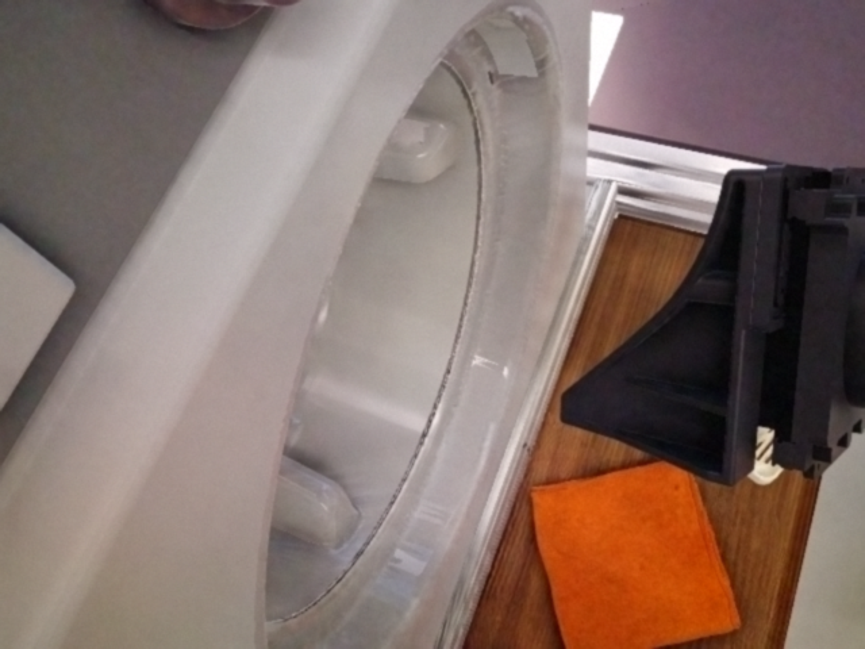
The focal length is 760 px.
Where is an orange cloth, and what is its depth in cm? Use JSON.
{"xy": [664, 588], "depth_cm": 44.7}
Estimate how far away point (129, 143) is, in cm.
12.5
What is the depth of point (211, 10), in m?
0.125
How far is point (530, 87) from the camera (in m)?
0.335
